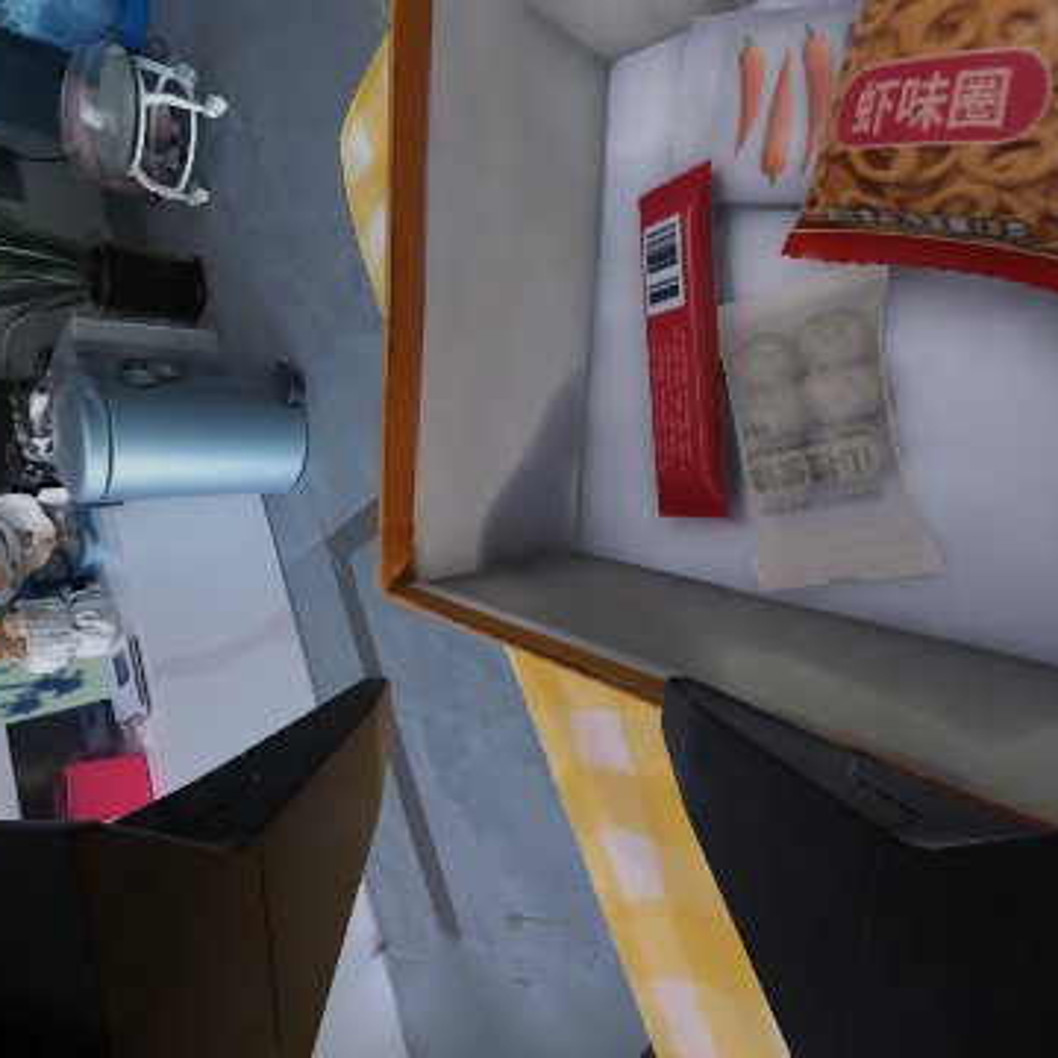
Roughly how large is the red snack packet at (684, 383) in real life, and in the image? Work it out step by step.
Physical span: about 12.1 cm
Edges: (674, 179), (692, 517)
Apparent span = sqrt((692 - 674)^2 + (517 - 179)^2) = 338 px
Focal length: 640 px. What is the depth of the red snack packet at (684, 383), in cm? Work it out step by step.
Depth = focal length * physical span / apparent span = 640 * 12.1 / 338 = 22.9 cm
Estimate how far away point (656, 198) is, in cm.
23.4
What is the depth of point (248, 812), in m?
0.061
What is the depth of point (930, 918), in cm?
5.2
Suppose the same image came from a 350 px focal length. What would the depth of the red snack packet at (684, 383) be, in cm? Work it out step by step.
Depth = focal length * physical span / apparent span = 350 * 12.1 / 338 = 12.5 cm
